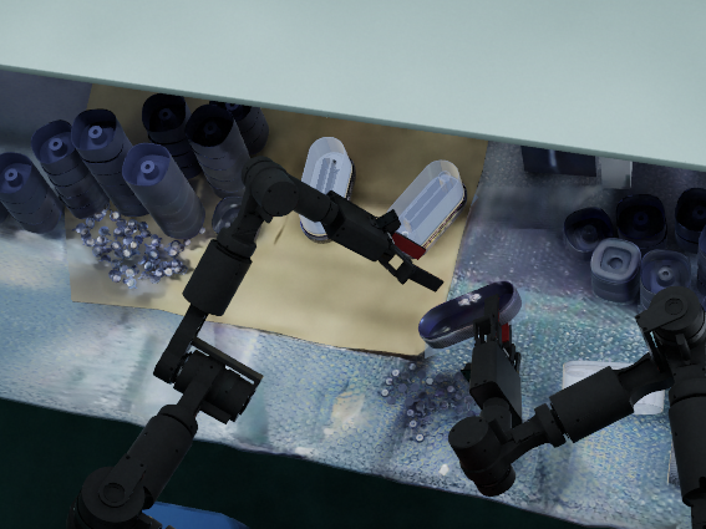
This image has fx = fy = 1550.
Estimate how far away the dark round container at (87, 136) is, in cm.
274.2
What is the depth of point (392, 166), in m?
2.809
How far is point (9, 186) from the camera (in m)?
2.778
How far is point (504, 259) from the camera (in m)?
2.697
